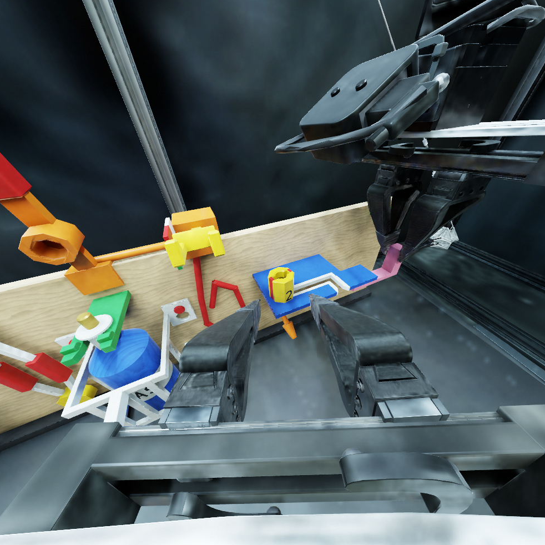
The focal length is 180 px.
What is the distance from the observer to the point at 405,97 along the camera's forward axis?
0.07 metres

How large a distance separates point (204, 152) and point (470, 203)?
29.5cm

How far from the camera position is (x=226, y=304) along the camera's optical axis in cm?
22.9

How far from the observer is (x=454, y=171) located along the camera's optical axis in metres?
0.13

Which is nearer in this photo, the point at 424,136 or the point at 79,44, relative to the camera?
the point at 424,136

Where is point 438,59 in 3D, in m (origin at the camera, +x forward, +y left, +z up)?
(0.089, -0.081, 0.104)

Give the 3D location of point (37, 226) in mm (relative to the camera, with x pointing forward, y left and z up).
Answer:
(114, 150, 29)

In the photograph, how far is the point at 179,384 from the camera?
6.7 cm

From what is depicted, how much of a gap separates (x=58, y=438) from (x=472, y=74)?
47.8 cm

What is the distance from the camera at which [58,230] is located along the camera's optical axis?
117mm

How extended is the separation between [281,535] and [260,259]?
0.19m

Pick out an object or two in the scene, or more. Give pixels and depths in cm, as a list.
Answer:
- yellow octagonal cylinder (286, 287): 16.6 cm

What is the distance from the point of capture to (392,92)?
8.1 centimetres

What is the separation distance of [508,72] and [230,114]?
46.0 centimetres

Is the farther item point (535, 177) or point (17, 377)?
point (17, 377)

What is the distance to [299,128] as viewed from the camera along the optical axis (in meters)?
0.26

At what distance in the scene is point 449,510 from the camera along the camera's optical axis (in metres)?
0.05

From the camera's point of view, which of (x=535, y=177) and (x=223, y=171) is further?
(x=223, y=171)
